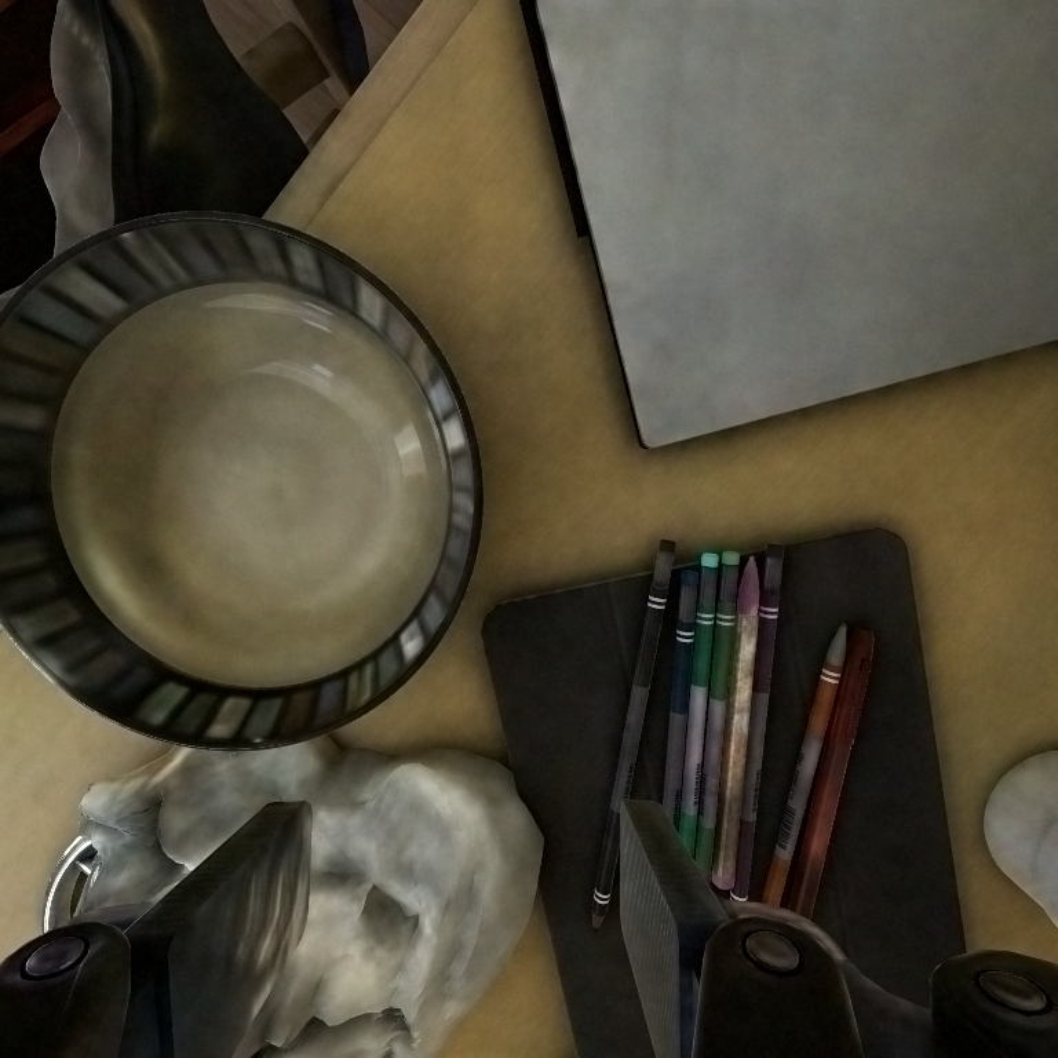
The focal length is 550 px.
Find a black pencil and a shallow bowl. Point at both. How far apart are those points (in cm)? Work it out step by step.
Black pencil: at (613, 831), depth ≈ 25.7 cm
Shallow bowl: at (190, 531), depth ≈ 25.6 cm
Gap in the image plane ≈ 23.9 cm
Depth gap = 25.7 - 25.6 = 0.1 cm
Total distance = sqrt(gap in the image plane^2 + depth gap^2) = sqrt(23.9^2 + 0.1^2) = 23.9 cm
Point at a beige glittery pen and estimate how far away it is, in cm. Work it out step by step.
Position in the image: (729, 776)
Opposite edges: (722, 888), (752, 556)
Apparent size = sqrt((752 - 722)^2 + (888 - 556)^2) = 333 px
Actual size ≈ 15.4 cm
Depth = focal length * actual size / apparent size = 550 * 15.4 / 333 = 25.4 cm
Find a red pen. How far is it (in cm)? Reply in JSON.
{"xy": [841, 711], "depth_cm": 24.5}
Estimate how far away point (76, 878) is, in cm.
28.3
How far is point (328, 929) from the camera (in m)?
0.226
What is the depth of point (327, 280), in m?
0.207
